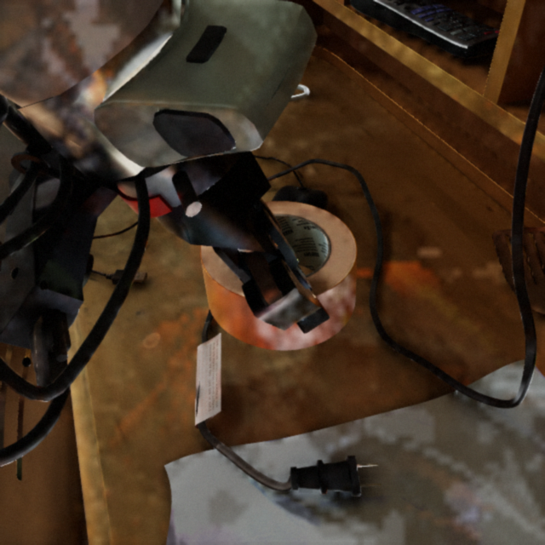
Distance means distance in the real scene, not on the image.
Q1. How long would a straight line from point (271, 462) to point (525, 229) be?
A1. 324 millimetres

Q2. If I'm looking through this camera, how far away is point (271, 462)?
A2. 377 millimetres

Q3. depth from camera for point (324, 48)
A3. 903 millimetres

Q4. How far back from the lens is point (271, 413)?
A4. 411 millimetres

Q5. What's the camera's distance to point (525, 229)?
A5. 515 millimetres

